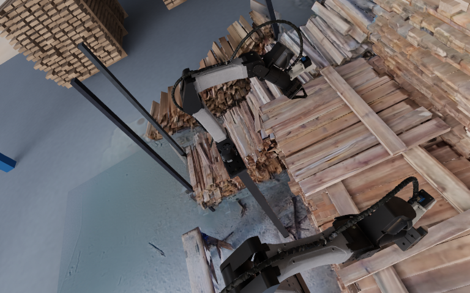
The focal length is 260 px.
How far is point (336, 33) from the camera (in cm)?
159.8
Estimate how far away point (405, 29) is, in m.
0.903
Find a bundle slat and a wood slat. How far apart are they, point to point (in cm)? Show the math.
Bundle slat: at (347, 119), depth: about 102.1 cm
Wood slat: at (346, 204), depth: about 86.7 cm
Difference across the image: about 30.6 cm
Depth difference = 102.1 - 86.7 = 15.4 cm
Distance = sqrt(difference across the image^2 + depth difference^2) = sqrt(30.6^2 + 15.4^2) = 34.3 cm
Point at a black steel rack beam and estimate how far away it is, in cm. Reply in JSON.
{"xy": [154, 154], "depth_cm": 170.4}
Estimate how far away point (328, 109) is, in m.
1.084
